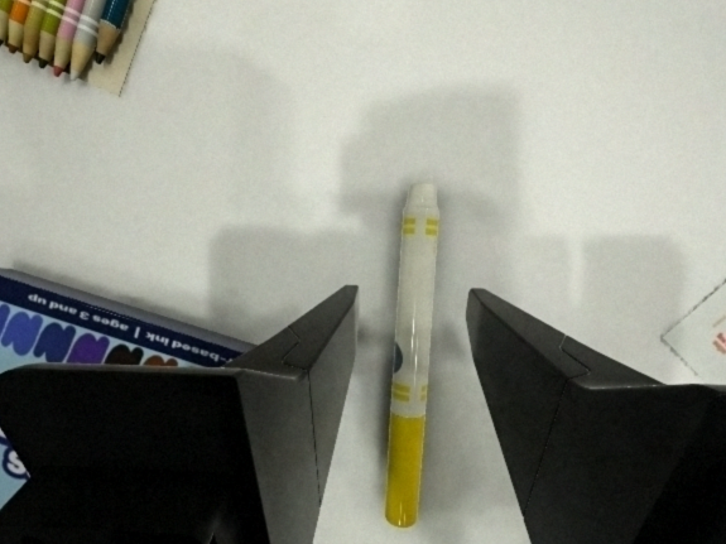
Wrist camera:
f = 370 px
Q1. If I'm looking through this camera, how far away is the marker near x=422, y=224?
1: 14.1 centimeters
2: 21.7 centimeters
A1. 1

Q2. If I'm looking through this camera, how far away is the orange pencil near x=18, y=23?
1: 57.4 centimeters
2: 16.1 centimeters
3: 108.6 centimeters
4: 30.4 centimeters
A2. 2

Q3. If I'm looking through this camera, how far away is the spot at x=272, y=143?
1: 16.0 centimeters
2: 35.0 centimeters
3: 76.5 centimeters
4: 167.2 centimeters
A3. 1

